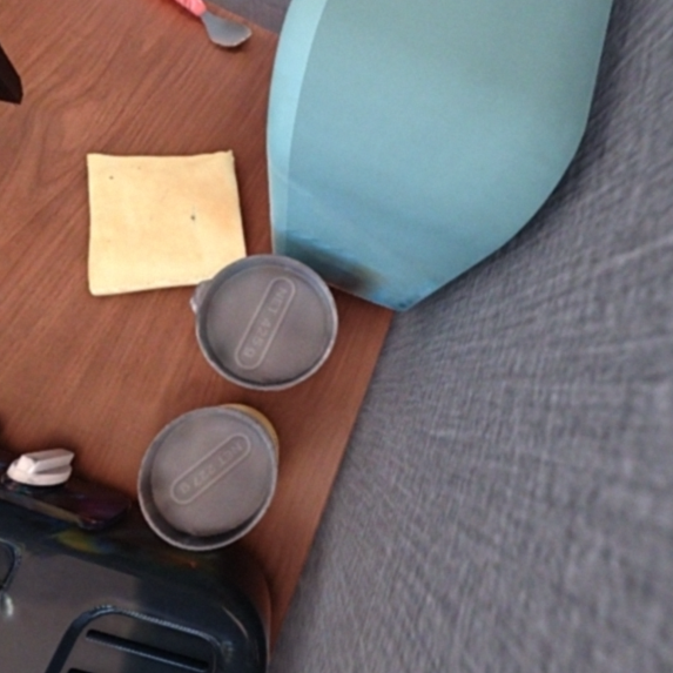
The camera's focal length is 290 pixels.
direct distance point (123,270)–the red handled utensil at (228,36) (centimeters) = 23.4
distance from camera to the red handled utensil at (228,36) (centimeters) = 25.9
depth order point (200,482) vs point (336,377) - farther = point (336,377)
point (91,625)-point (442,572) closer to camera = point (442,572)
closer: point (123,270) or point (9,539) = point (9,539)
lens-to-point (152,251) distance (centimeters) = 20.3
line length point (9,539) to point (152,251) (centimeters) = 17.3
